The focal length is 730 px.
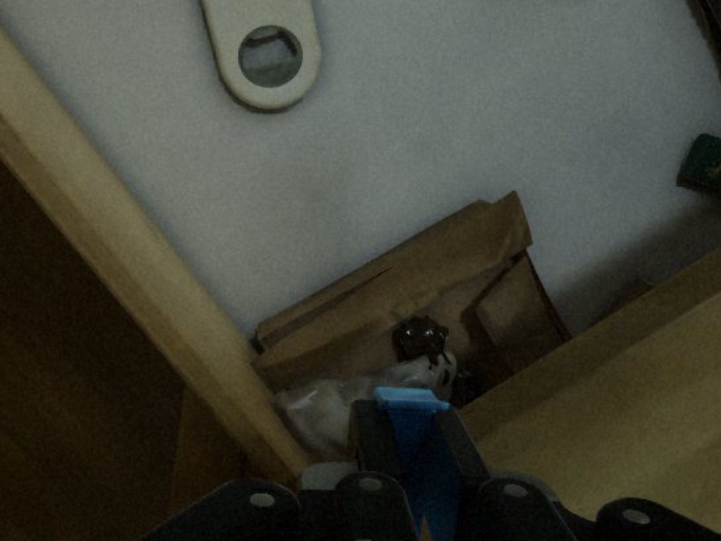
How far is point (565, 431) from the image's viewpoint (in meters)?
0.230

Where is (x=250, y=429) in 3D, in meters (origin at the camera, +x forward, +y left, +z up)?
(0.318, 0.049, -0.070)

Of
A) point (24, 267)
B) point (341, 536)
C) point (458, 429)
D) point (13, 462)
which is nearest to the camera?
point (341, 536)

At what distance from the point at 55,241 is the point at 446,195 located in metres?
0.830

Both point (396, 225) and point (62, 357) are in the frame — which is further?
point (62, 357)

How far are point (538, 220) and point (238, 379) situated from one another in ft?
0.624

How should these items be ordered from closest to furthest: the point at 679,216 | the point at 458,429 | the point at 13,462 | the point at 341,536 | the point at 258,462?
the point at 341,536
the point at 458,429
the point at 258,462
the point at 679,216
the point at 13,462

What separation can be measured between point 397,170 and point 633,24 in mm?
140

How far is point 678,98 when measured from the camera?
1.339 feet

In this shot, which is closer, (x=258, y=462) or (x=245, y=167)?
(x=258, y=462)

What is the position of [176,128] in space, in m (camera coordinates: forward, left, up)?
(0.368, 0.093, 0.072)

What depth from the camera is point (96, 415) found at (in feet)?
3.790

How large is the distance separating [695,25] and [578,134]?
0.258 ft

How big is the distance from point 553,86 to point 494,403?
0.711ft

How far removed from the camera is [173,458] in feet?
3.938

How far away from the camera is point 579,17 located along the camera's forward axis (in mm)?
387

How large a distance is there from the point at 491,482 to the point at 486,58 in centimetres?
29.8

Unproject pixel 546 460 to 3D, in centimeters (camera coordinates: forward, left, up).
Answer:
(23.2, -5.8, -5.9)

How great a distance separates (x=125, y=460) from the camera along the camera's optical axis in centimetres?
118.7

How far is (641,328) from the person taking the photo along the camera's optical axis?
0.230 metres

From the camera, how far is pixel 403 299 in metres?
0.379

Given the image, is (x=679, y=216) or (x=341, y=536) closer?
(x=341, y=536)

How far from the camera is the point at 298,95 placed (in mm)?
365
